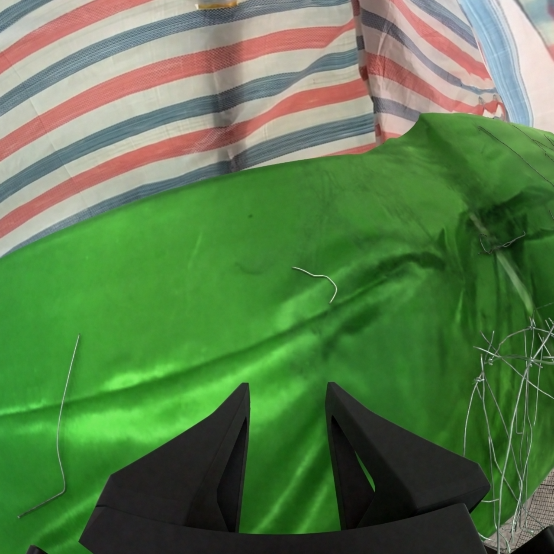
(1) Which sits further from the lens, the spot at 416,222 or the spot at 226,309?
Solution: spot at 416,222
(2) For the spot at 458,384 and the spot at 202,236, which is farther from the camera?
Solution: spot at 202,236
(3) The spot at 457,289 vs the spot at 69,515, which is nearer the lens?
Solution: spot at 69,515
